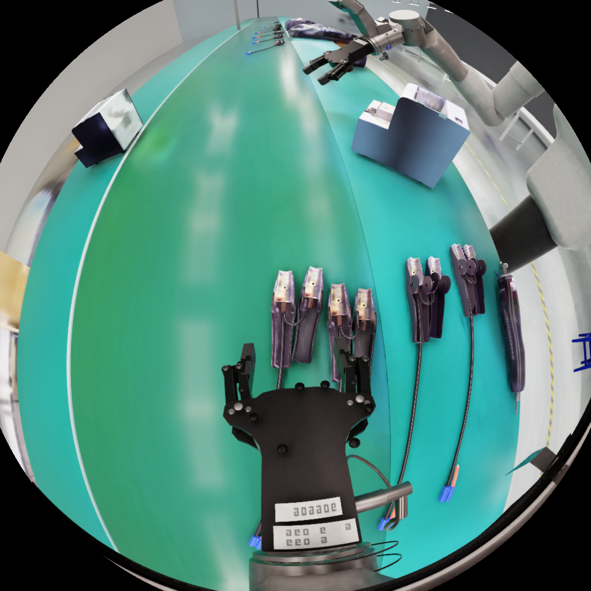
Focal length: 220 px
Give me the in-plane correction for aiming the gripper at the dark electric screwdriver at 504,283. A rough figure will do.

Lining up the fingers on the dark electric screwdriver at 504,283 means moving them 0.36 m right and 0.02 m up.

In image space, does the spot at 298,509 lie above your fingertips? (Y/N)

N.

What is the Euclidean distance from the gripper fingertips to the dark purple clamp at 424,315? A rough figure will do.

The dark purple clamp at 424,315 is located 0.19 m from the end effector's fingertips.

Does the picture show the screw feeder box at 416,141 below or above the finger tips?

In the picture, the screw feeder box at 416,141 is above the finger tips.

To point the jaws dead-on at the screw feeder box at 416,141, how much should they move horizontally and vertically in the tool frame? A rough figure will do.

Pointing the fingers straight at the screw feeder box at 416,141 calls for a shift of 0.21 m right and 0.22 m up.

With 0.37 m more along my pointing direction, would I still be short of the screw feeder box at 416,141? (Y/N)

N

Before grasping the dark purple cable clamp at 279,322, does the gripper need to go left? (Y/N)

Y

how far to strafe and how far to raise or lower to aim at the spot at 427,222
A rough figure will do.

To line the gripper up with the spot at 427,222, it should move 0.23 m right and 0.08 m up.

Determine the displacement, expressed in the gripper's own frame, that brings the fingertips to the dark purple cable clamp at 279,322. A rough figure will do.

The hand-frame displacement from the fingertips to the dark purple cable clamp at 279,322 is 0.01 m left, 0.03 m down and 0.08 m forward.

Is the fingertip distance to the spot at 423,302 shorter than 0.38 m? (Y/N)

Y

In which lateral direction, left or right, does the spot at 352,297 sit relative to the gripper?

With respect to the fingers, the spot at 352,297 is located on the right.

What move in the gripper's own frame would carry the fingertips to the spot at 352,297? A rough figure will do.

Using the gripper's own axes, the move from the fingertips to the spot at 352,297 is 0.08 m right, 0.01 m down and 0.10 m forward.

